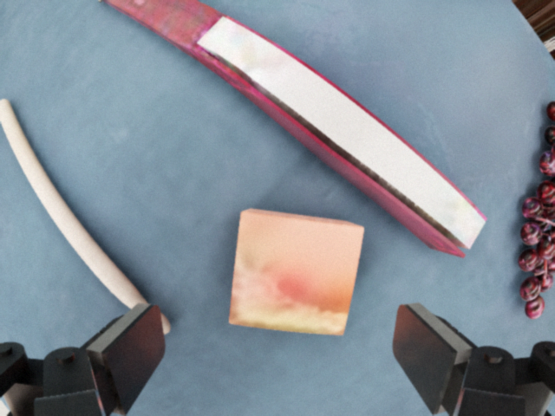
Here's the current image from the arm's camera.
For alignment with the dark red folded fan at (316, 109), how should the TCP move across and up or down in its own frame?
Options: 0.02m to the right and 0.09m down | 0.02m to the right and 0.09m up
0.02m to the right and 0.09m up
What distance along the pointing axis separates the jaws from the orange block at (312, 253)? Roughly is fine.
0.03m
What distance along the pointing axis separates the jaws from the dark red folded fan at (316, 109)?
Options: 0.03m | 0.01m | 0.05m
0.05m
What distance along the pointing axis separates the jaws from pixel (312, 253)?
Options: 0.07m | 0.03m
0.03m
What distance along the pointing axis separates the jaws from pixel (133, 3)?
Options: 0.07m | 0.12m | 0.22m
0.07m
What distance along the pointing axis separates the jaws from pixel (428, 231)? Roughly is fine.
0.04m
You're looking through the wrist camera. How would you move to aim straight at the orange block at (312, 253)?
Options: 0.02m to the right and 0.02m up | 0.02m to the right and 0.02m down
0.02m to the right and 0.02m up
